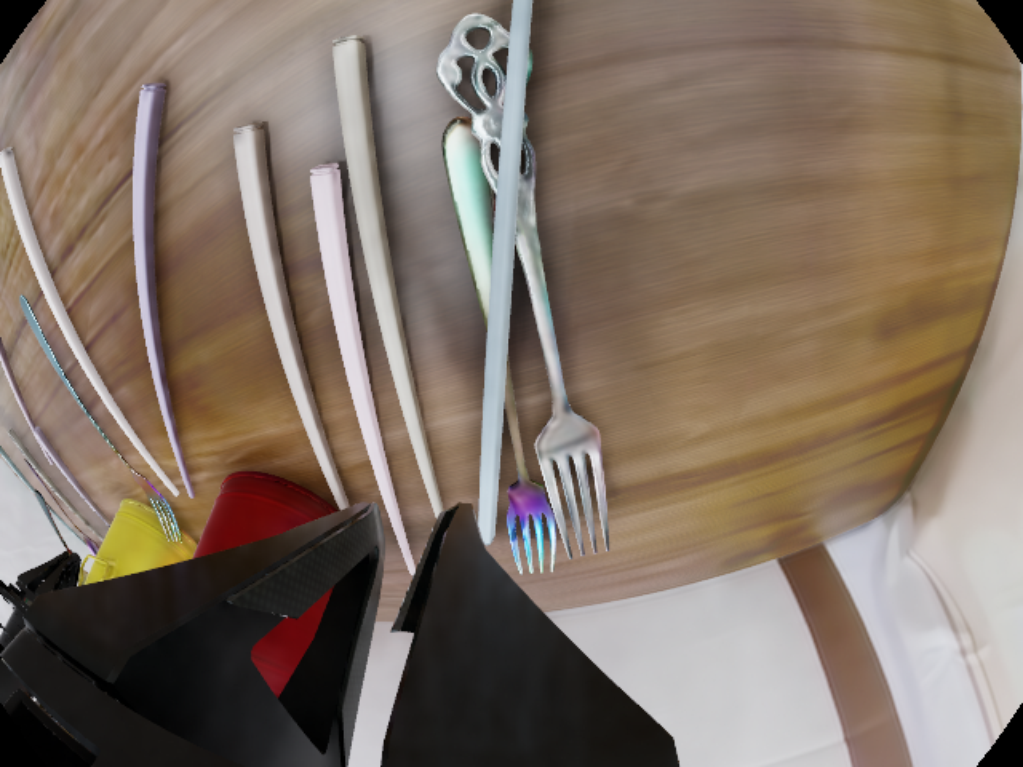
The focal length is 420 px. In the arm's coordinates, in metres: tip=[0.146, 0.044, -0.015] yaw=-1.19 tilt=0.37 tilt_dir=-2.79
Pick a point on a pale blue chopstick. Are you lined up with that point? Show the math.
Pale blue chopstick: at (509, 198)
Going straight down, the gripper lands at: (451, 372)
Offset right in the picture: about 0.021 m
Offset up in the picture: about 0.064 m
Picture right, in the arm's axes = (cos(yaw), sin(yaw)) = (cos(-1.19), sin(-1.19)) = (0.372, -0.928)
Picture up, in the arm's axes = (-sin(yaw), cos(yaw)) = (0.928, 0.372)
Move = offset right * picture right + offset up * picture up = 0.021 * (0.372, -0.928) + 0.064 * (0.928, 0.372) = (0.067, 0.004) m
Target = tip + move = (0.146, 0.044) + (0.067, 0.004) = (0.213, 0.048) m
Distance to move = sqrt(0.067^2 + 0.004^2) = 0.067 m
Lined up (within 0.02 m)? 0.067 >= 0.02, so no
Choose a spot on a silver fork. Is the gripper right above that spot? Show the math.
Silver fork: at (573, 437)
Going straight down, the gripper lands at: (451, 372)
Offset right in the picture: about 0.046 m
Offset up in the picture: about -0.030 m
Picture right, in the arm's axes = (cos(yaw), sin(yaw)) = (cos(-1.19), sin(-1.19)) = (0.372, -0.928)
Picture up, in the arm's axes = (-sin(yaw), cos(yaw)) = (0.928, 0.372)
Move = offset right * picture right + offset up * picture up = 0.046 * (0.372, -0.928) + (-0.030) * (0.928, 0.372) = (-0.011, -0.054) m
Target = tip + move = (0.146, 0.044) + (-0.011, -0.054) = (0.135, -0.010) m
Distance to move = sqrt((-0.011)^2 + (-0.054)^2) = 0.055 m
Lined up (within 0.02 m)? 0.055 >= 0.02, so no
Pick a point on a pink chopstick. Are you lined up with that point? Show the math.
Pink chopstick: at (333, 238)
Going straight down, the gripper lands at: (451, 372)
Offset right in the picture: about -0.029 m
Offset up in the picture: about 0.054 m
Picture right, in the arm's axes = (cos(yaw), sin(yaw)) = (cos(-1.19), sin(-1.19)) = (0.372, -0.928)
Picture up, in the arm's axes = (-sin(yaw), cos(yaw)) = (0.928, 0.372)
Move = offset right * picture right + offset up * picture up = -0.029 * (0.372, -0.928) + 0.054 * (0.928, 0.372) = (0.039, 0.047) m
Target = tip + move = (0.146, 0.044) + (0.039, 0.047) = (0.185, 0.091) m
Distance to move = sqrt(0.039^2 + 0.047^2) = 0.061 m
Lined up (within 0.02 m)? 0.061 >= 0.02, so no
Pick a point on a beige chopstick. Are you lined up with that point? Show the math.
Beige chopstick: at (262, 237)
Going straight down, the gripper lands at: (451, 372)
Offset right in the picture: about -0.054 m
Offset up in the picture: about 0.057 m
Picture right, in the arm's axes = (cos(yaw), sin(yaw)) = (cos(-1.19), sin(-1.19)) = (0.372, -0.928)
Picture up, in the arm's axes = (-sin(yaw), cos(yaw)) = (0.928, 0.372)
Move = offset right * picture right + offset up * picture up = -0.054 * (0.372, -0.928) + 0.057 * (0.928, 0.372) = (0.033, 0.071) m
Target = tip + move = (0.146, 0.044) + (0.033, 0.071) = (0.179, 0.115) m
Distance to move = sqrt(0.033^2 + 0.071^2) = 0.078 m
Lined up (within 0.02 m)? 0.078 >= 0.02, so no
